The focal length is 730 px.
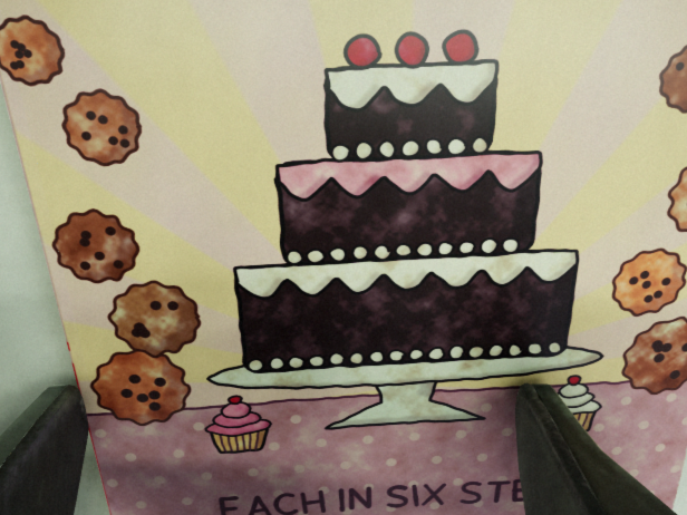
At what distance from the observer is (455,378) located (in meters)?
0.15

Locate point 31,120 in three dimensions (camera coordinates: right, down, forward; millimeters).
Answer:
(-51, -22, 119)

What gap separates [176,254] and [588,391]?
8.9 cm

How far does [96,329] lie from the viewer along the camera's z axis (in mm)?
139

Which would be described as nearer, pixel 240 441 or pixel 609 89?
pixel 609 89

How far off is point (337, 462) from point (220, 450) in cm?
2.6

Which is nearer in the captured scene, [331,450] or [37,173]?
[37,173]

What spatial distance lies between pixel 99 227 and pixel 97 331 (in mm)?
22

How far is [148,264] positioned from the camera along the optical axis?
0.437ft

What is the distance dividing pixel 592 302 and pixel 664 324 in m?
0.02

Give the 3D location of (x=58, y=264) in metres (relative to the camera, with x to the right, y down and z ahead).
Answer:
(-0.052, 0.001, 0.132)

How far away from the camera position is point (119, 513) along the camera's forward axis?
0.532 feet

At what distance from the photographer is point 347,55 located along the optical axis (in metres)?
0.12

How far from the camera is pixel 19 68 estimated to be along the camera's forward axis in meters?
0.12

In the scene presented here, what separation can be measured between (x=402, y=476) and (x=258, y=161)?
0.08 m

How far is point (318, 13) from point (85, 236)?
0.06 metres

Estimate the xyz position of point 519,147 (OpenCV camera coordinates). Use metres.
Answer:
(0.031, -0.019, 0.127)

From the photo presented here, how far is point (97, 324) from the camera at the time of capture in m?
0.14

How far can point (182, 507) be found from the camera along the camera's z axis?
0.533 ft

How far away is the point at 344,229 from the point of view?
0.13 metres
